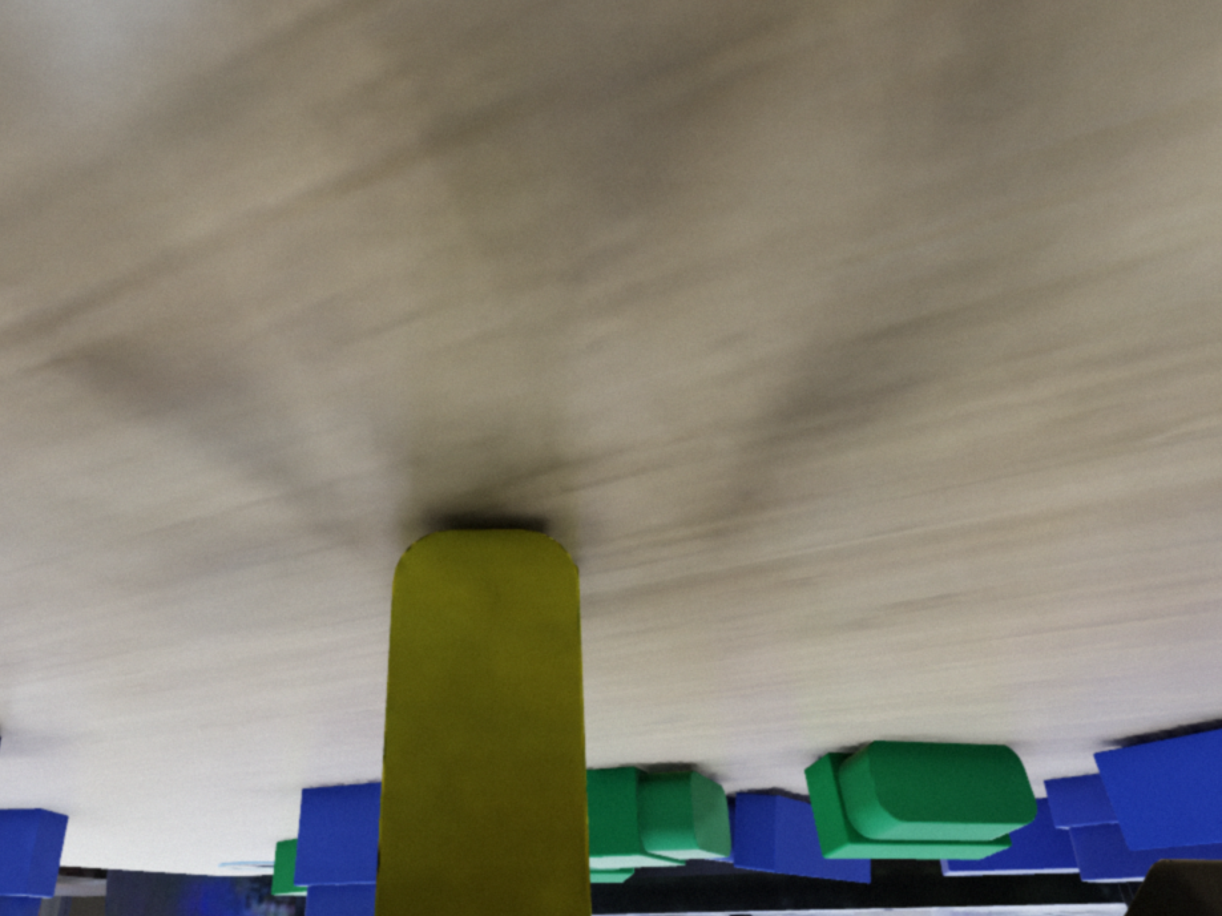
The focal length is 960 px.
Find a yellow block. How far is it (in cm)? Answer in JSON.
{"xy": [487, 669], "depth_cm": 13.8}
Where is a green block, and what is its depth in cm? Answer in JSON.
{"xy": [950, 787], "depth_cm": 31.8}
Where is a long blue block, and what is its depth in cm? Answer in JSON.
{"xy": [1194, 795], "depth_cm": 29.8}
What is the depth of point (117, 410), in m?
0.12
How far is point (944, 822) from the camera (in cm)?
31.0
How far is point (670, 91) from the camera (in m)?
0.07
